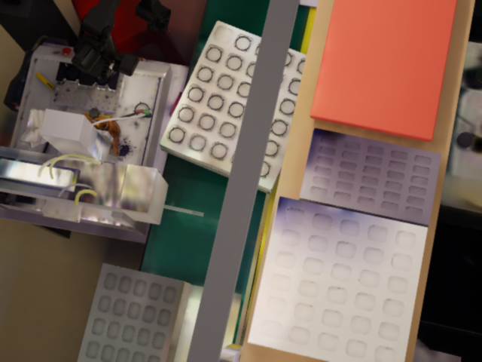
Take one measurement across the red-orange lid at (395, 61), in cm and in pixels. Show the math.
Real span ≈ 29.1 cm
Edges: (324, 47), (445, 71)
Apparent span = √((445 − 324)² + (71 − 47)²) = 123 px
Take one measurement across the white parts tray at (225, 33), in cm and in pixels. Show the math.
Real span ≈ 43.7 cm
Edges: (193, 161), (244, 30)
Apparent span = √((244 − 193)² + (161 − 30)²) = 141 px
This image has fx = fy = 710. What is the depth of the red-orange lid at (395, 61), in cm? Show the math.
Distance from the camera = focal length × real span ÷ apparent span = 710 × 29.1 ÷ 123 = 168.0 cm
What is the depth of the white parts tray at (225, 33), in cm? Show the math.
Distance from the camera = focal length × real span ÷ apparent span = 710 × 43.7 ÷ 141 = 220.0 cm
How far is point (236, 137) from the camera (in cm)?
210.4
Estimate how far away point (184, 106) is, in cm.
213.7
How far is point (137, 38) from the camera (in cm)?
262.8
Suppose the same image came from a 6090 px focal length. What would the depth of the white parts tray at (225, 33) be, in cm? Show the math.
Distance from the camera = focal length × real span ÷ apparent span = 6090 × 43.7 ÷ 141 = 1887.5 cm
